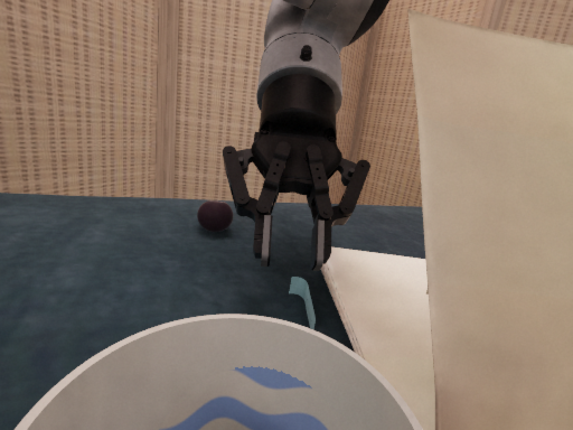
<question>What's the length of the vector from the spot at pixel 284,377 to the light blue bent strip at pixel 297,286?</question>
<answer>about 0.202 meters</answer>
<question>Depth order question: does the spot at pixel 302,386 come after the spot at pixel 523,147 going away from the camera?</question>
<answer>no</answer>
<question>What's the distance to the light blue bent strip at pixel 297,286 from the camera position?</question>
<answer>about 0.308 meters</answer>
